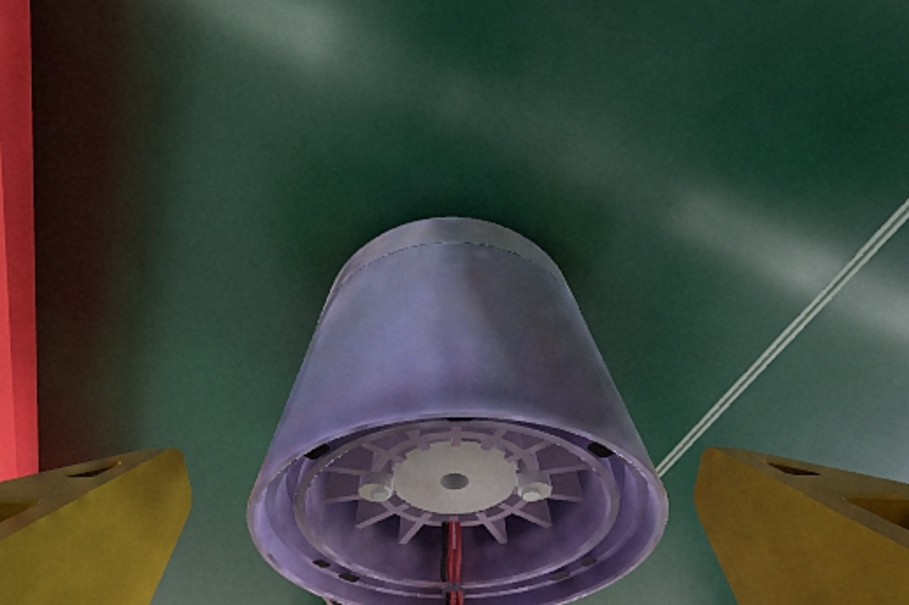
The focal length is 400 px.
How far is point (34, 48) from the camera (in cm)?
8.5
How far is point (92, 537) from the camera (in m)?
0.055
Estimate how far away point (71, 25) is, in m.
0.083
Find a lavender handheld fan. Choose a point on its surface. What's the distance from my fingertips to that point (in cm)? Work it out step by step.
Where the fingertips would meet: at (443, 467), depth ≈ 7.6 cm
Lavender handheld fan: at (423, 355), depth ≈ 5.3 cm
Forward = object depth - fingertip depth = 5.3 - 7.6 = -2.3 cm
Right of the fingertips ≈ -0.3 cm
Down from the fingertips ≈ -2.6 cm
Total distance = √(forward² + right² + down²) = √((-2.3)² + (-0.3)² + (-2.6)²) = 3.5 cm
